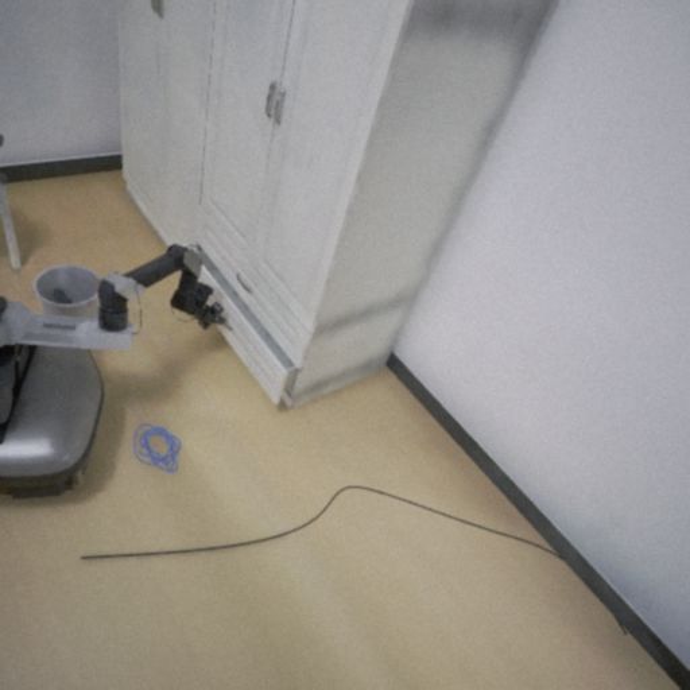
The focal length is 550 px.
| further back: the cabinet drawer at (264,303) or the cabinet door at (140,130) | cabinet door |
| further back: the spot at (93,73) or the spot at (177,35) | spot at (93,73) |
| further back: the spot at (99,0) or the spot at (116,120) | spot at (116,120) |
| further back: the spot at (612,585) or the spot at (371,55) | spot at (612,585) |
